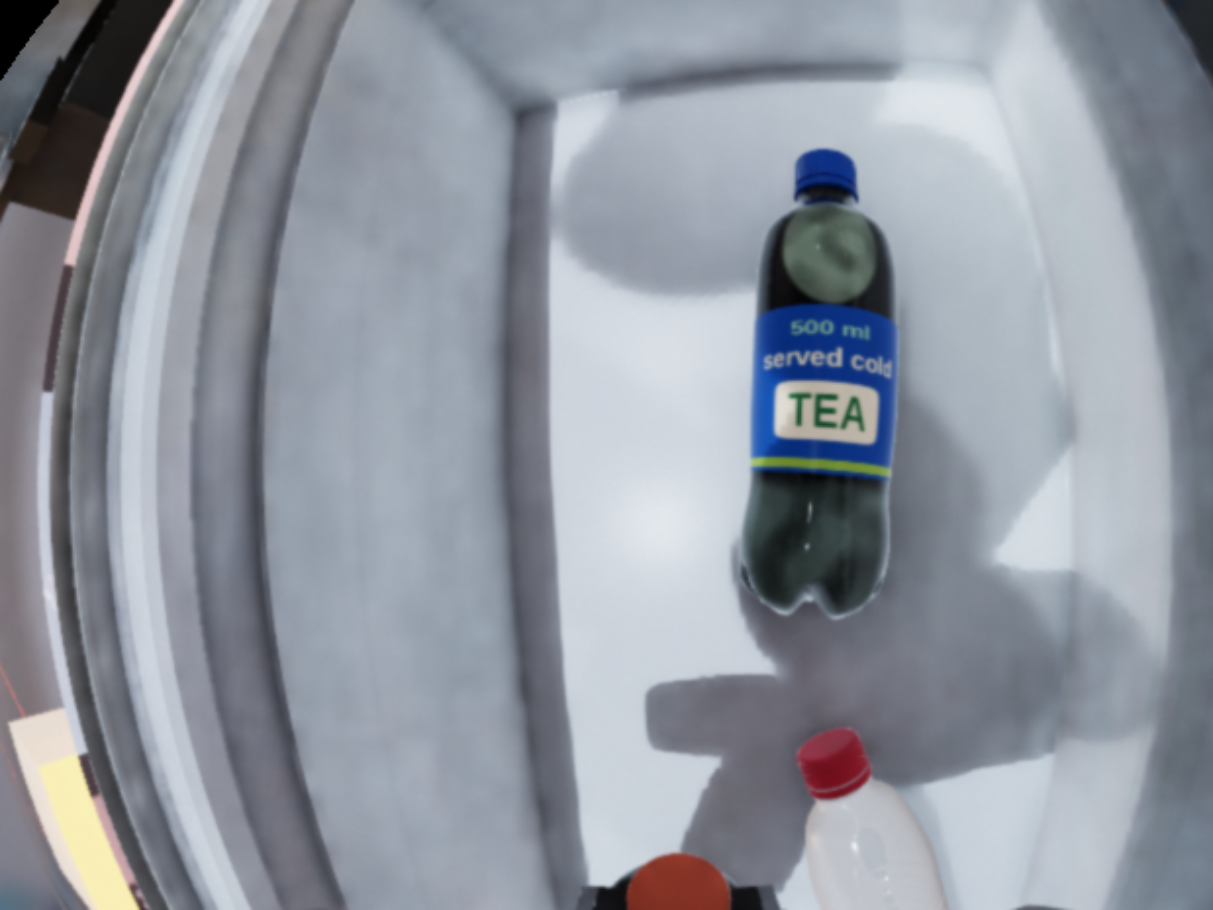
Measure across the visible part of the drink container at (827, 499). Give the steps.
True size ≈ 5.9 cm
Edges: (750, 396), (897, 406)
Size in the image = √((897 − 750)² + (406 − 396)²) = 147 px
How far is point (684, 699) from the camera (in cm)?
27.5
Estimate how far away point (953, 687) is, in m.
0.248
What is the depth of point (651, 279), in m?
0.271
